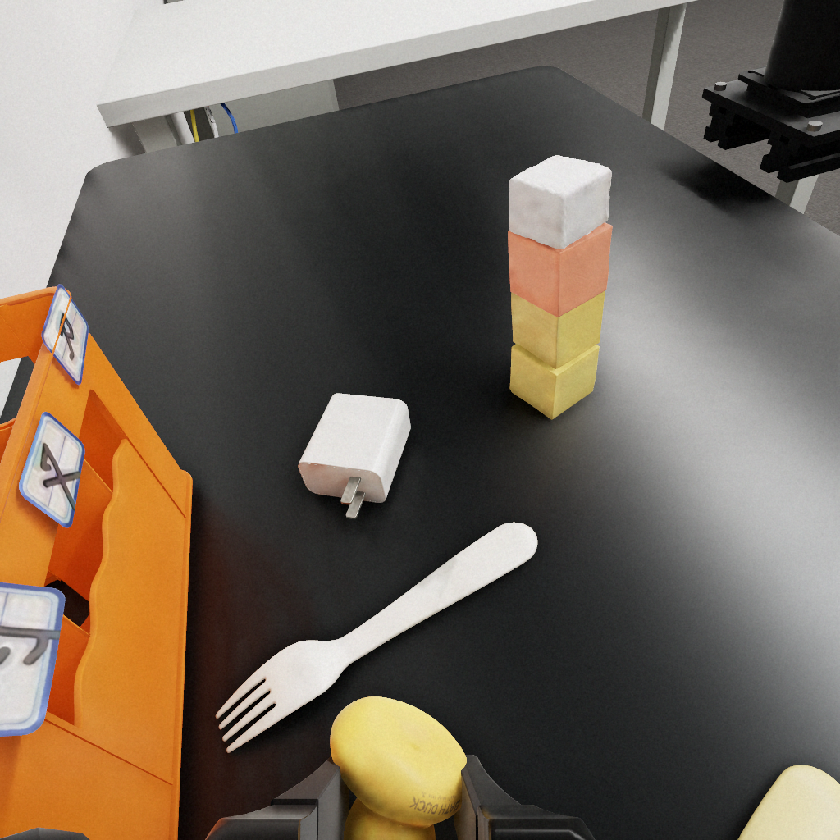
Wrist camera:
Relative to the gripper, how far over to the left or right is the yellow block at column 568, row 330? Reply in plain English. Relative to the jaws, the side-to-side position of the yellow block at column 568, row 330 is 0.079 m right.
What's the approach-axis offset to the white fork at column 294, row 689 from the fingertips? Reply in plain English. Along the tool axis, the white fork sits beyond the tool tip by 0.041 m.
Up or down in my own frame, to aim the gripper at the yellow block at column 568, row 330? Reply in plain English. To aim directly at the yellow block at column 568, row 330, the end effector must shift, in its own frame, up.
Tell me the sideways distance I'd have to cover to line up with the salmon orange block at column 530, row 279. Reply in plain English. Compared with the fingertips, the salmon orange block at column 530, row 279 sits off to the side by 0.058 m right.
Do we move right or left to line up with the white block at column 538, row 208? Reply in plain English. With the gripper as reference, the white block at column 538, row 208 sits to the right.
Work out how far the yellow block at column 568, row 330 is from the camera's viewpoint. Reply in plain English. The distance between the lens and the yellow block at column 568, row 330 is 0.290 m.
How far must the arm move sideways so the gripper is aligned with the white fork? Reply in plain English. The sideways correction needed to align the end effector with the white fork is 0.046 m left.
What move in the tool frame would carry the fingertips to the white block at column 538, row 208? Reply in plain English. In the end effector's own frame, reaching the white block at column 538, row 208 takes a move of 0.057 m right, 0.219 m up and 0.045 m forward.
